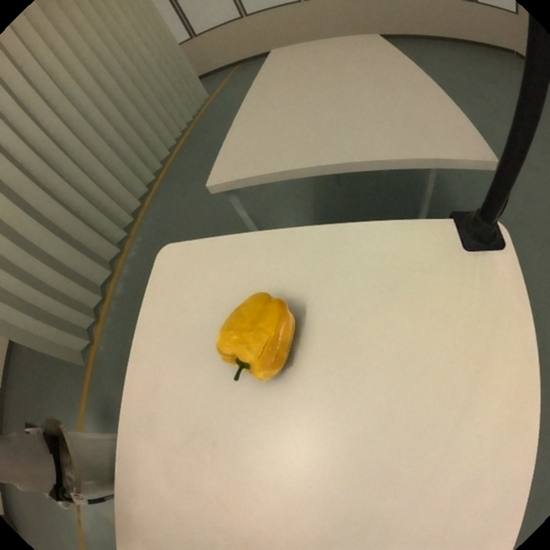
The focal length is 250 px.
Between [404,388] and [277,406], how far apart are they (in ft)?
0.474

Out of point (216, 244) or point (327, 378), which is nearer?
point (327, 378)

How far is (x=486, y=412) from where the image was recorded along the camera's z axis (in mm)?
178

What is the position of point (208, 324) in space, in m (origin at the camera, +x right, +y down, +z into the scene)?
(-0.094, 0.070, 0.342)

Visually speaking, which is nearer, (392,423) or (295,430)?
(392,423)

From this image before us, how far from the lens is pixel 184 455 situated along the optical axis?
262 mm

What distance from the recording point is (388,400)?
229 millimetres

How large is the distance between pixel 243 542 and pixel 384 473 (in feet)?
0.650

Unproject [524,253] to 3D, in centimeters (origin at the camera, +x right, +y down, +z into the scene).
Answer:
(126.8, -10.7, 82.6)

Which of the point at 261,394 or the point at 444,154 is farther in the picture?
the point at 444,154

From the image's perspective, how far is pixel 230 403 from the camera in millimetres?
280

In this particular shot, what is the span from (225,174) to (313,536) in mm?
620

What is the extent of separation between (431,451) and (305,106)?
71.7 cm

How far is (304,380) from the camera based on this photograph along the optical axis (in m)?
0.268

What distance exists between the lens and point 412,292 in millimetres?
272

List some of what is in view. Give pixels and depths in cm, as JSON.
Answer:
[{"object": "white table", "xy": [314, 83], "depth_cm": 60.5}, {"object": "yellow pepper", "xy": [249, 336], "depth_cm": 23.9}]

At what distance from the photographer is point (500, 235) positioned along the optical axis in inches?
9.87

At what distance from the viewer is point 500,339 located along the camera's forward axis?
20.6cm
